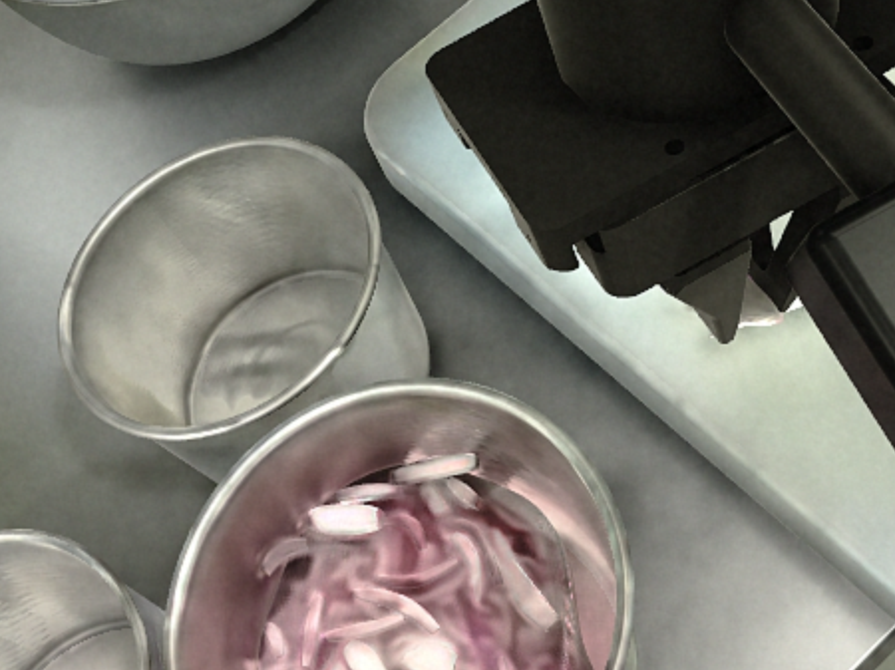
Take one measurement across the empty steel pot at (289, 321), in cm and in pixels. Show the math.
Physical size ≈ 12.2 cm
Opposite edges: (69, 384), (379, 228)
Size in pixels = √((379 − 69)² + (384 − 228)²) = 347 px
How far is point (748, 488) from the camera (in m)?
0.377
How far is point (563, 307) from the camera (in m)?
0.408
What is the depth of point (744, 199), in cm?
21.6
